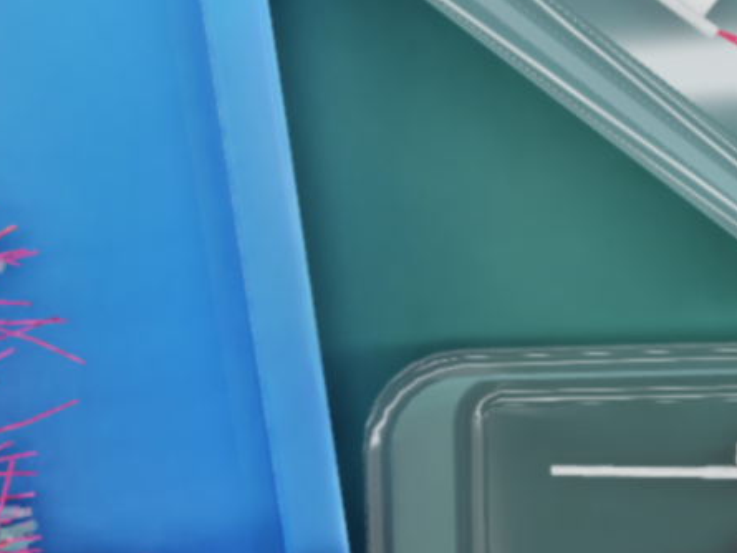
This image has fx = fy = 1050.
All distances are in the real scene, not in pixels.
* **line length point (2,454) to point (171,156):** 0.091 m
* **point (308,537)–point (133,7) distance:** 0.137 m
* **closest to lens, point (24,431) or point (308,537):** point (308,537)
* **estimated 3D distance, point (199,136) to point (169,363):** 0.059 m
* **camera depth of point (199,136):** 0.268 m
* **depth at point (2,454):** 0.281 m
